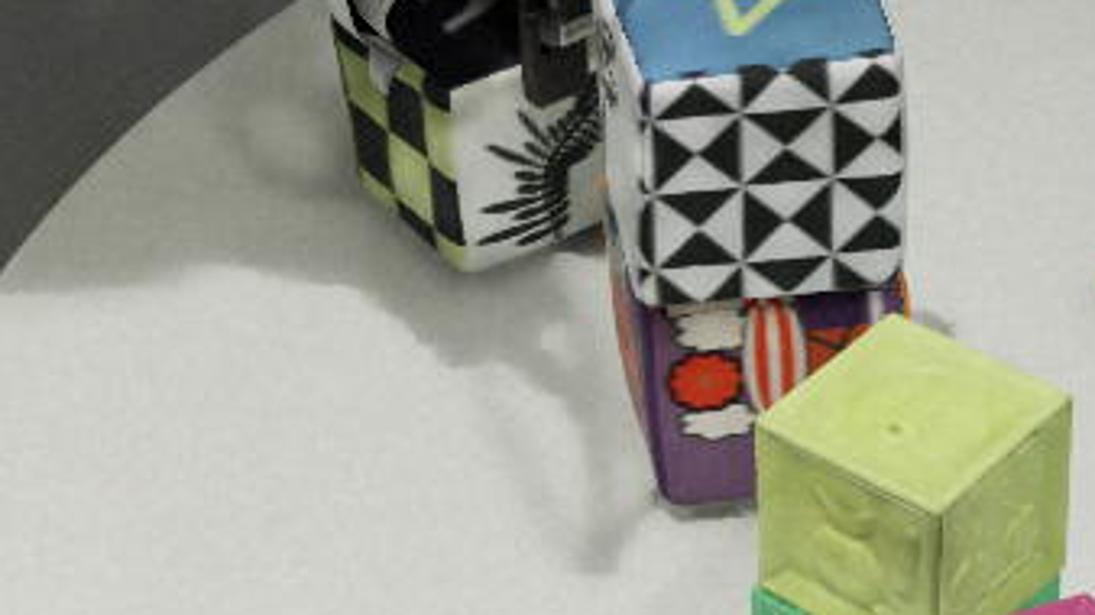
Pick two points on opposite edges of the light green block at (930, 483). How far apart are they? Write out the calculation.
Real size ≈ 7.3 cm
Opposite edges: (758, 483), (1069, 483)
Size in the image = 1069 - 758 = 311 px
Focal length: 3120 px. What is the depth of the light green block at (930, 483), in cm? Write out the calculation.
Depth = focal length × real size / size in the image = 3120 × 7.3 / 311 = 73.2 cm
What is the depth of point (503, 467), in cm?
96.0
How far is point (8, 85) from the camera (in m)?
2.154
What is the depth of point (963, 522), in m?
0.708
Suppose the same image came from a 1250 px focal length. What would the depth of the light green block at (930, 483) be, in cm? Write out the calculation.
Depth = focal length × real size / size in the image = 1250 × 7.3 / 311 = 29.3 cm
